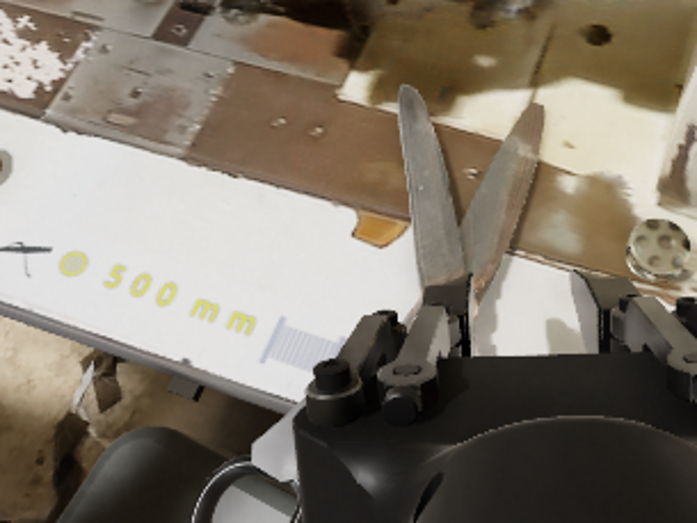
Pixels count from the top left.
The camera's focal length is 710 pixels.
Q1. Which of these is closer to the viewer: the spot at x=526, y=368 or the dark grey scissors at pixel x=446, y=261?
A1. spot at x=526, y=368

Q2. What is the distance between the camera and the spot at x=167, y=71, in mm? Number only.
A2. 362

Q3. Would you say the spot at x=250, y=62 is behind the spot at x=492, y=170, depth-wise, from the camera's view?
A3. Yes.

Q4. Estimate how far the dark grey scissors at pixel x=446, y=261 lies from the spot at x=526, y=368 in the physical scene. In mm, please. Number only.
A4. 145

